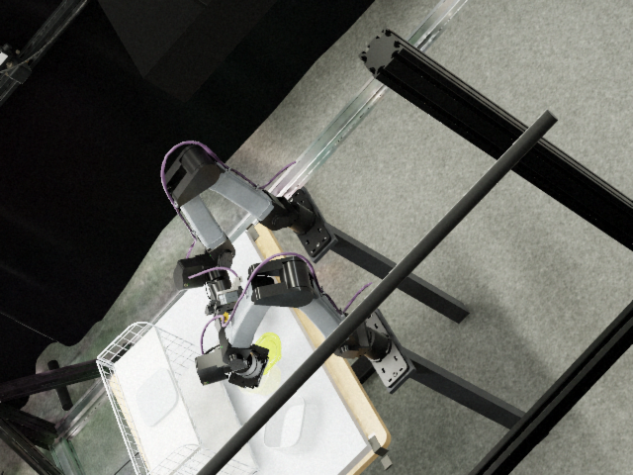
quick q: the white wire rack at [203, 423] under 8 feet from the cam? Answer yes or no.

no

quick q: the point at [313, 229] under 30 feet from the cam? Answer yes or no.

yes

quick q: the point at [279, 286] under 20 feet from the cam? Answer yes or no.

yes

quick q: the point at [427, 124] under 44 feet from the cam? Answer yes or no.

yes

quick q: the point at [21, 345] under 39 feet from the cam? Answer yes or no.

yes

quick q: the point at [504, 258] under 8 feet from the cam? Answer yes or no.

no

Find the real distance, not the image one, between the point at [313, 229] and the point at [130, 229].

3.7 feet

